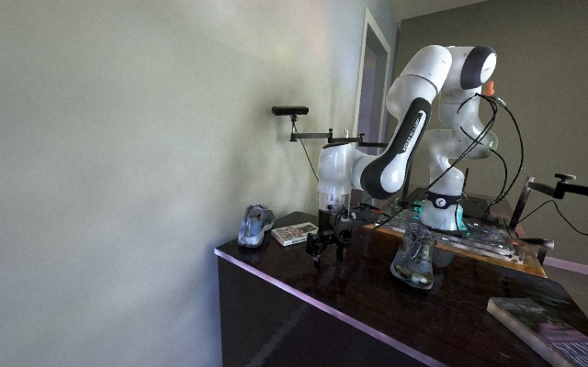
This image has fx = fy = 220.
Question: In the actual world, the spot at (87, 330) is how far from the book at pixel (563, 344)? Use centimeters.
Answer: approximately 97.8 cm

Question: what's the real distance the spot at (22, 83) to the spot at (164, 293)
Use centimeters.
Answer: approximately 58.4 cm

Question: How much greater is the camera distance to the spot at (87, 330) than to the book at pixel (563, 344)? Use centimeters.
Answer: approximately 12.5 cm

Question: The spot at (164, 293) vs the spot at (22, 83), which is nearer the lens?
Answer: the spot at (22, 83)

